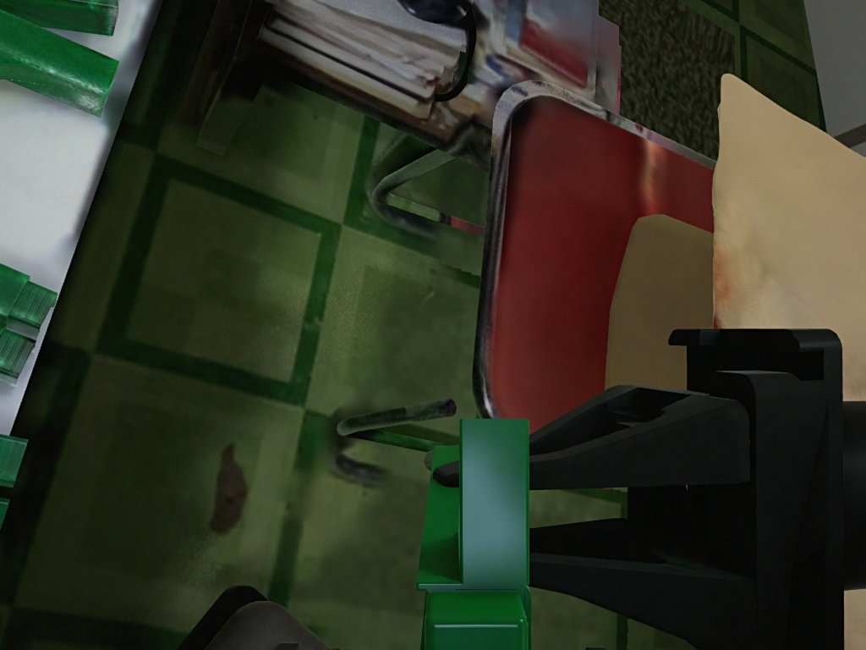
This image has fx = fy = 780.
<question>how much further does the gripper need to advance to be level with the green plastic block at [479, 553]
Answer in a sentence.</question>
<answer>Moving straight along its axis, the tool tip reaches the level of the green plastic block at [479, 553] after 1.0 in.</answer>
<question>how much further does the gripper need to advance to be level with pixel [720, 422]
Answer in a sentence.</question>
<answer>Moving straight along its axis, the tool tip reaches the level of pixel [720, 422] after 3.7 in.</answer>
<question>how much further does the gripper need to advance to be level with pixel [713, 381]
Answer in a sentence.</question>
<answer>Moving straight along its axis, the tool tip reaches the level of pixel [713, 381] after 4.5 in.</answer>
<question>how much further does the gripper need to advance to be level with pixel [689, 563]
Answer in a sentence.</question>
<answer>Moving straight along its axis, the tool tip reaches the level of pixel [689, 563] after 3.7 in.</answer>
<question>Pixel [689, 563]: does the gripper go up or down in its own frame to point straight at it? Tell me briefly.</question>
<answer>Go down.</answer>
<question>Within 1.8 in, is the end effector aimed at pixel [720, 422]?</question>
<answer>Nope.</answer>
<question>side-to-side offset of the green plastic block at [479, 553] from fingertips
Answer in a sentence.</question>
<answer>To be in line with the green plastic block at [479, 553], the fingertips should slide 0.2 in right.</answer>
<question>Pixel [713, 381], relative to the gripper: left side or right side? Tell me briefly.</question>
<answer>To center on pixel [713, 381], the arm must translate right.</answer>
